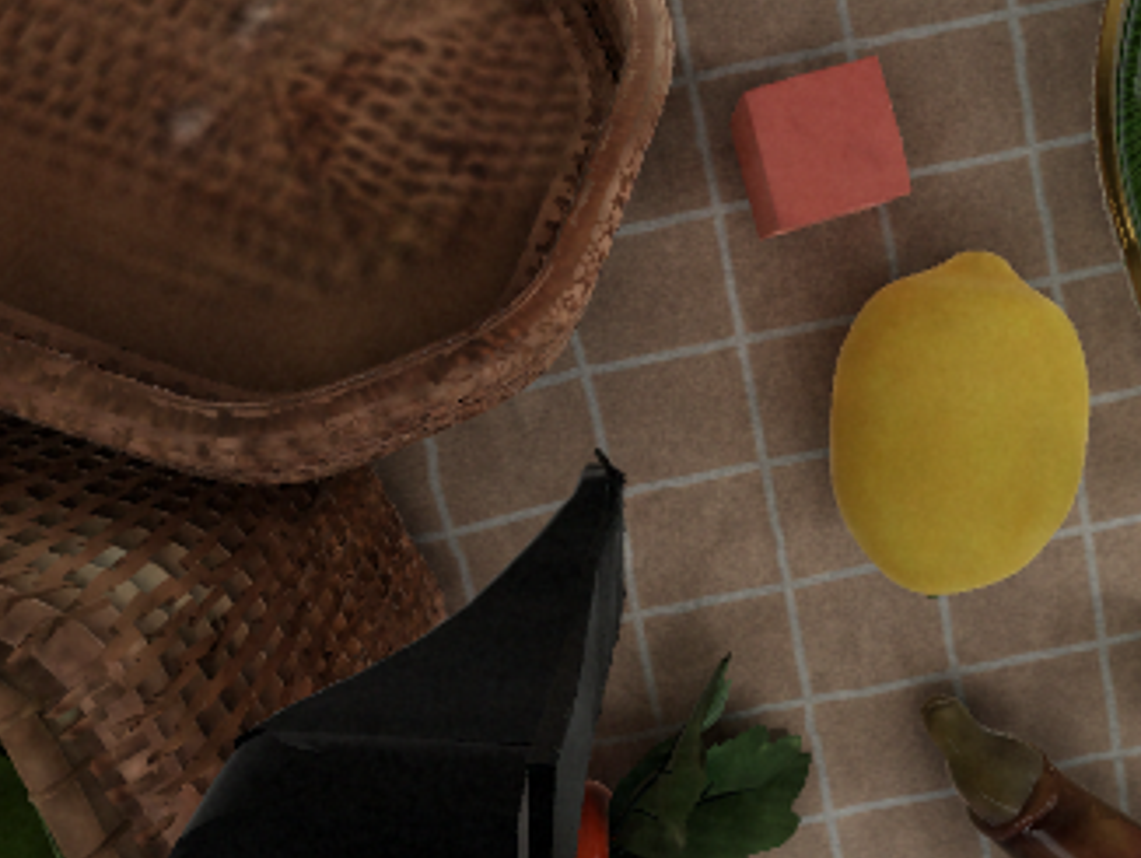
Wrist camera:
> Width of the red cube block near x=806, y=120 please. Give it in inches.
I'd estimate 1.6 in.
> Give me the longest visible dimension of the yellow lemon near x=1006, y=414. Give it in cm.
8.4 cm or so.
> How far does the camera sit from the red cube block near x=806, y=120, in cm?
The red cube block near x=806, y=120 sits about 19.4 cm away.
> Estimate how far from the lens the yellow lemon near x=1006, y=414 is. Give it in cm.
17.5 cm or so.
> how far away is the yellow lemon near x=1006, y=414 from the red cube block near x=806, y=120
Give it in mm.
Just about 85 mm.
